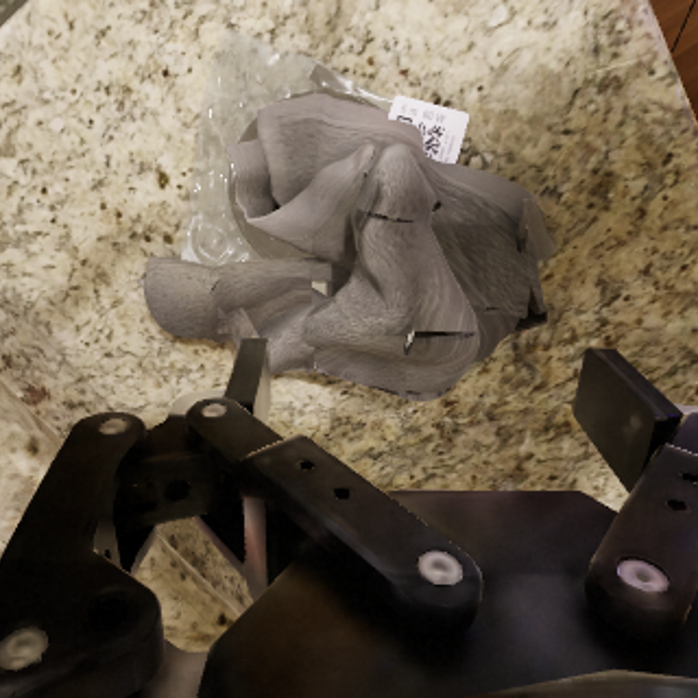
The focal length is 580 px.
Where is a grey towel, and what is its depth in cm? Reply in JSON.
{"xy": [384, 278], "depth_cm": 31.6}
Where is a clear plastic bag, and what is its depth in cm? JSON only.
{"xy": [227, 232], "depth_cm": 40.0}
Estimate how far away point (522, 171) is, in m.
0.40
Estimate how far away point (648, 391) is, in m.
0.13
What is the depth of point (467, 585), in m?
0.07
